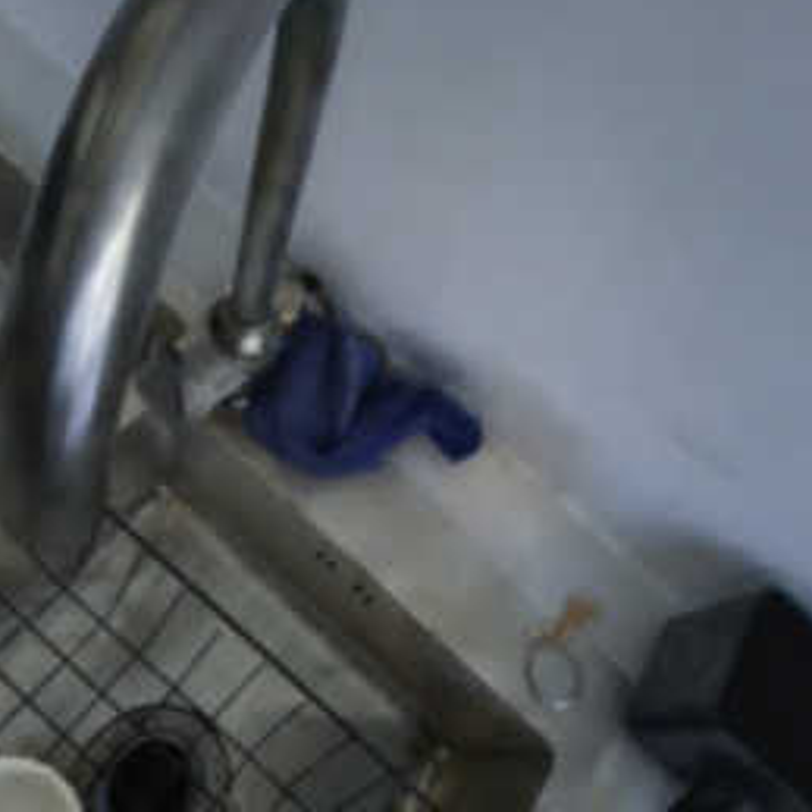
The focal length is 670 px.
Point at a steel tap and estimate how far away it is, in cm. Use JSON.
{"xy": [227, 330], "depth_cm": 38.7}
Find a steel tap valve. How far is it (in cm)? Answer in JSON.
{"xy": [195, 384], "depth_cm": 38.3}
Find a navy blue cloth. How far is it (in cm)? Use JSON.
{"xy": [296, 402], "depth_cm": 41.0}
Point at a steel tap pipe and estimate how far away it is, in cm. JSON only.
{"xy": [42, 431], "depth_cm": 11.7}
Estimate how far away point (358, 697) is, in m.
0.548
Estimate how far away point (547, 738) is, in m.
0.414
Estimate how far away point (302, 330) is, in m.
0.422
